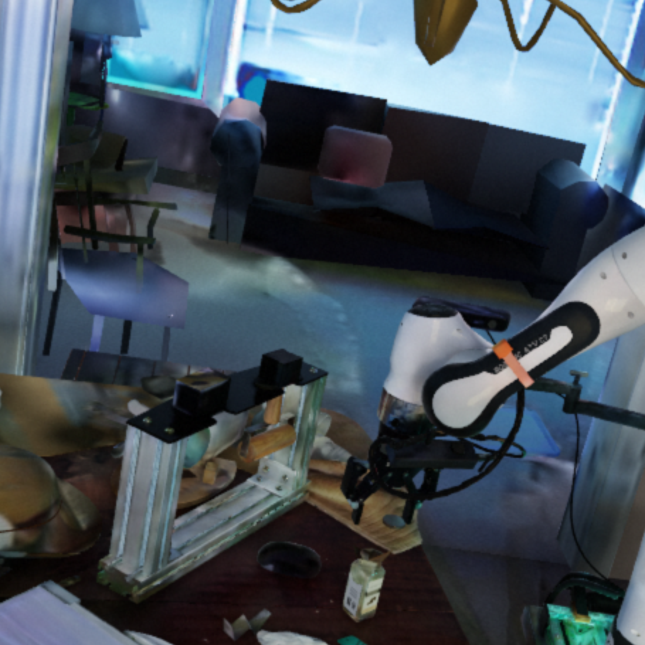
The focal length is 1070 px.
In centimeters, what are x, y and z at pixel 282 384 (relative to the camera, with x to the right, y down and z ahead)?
(-6.4, 10.2, 175.1)

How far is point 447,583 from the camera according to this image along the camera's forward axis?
3215 millimetres

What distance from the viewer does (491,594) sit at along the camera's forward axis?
10.497ft

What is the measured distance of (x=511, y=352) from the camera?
4.391 feet

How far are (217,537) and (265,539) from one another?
0.122 m

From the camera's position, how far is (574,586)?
1.764 meters

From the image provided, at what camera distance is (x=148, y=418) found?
60.81 inches

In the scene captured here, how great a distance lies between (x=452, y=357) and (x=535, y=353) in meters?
0.144

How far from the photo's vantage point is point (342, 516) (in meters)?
1.923

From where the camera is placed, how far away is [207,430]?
5.494ft

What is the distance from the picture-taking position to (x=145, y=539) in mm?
1583

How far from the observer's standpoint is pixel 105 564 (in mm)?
1592

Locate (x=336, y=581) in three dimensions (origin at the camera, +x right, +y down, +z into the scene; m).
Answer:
(0.023, 0.422, 1.728)

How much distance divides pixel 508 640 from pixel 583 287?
1.921 meters

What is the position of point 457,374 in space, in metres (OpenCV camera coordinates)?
(0.173, 0.067, 1.365)
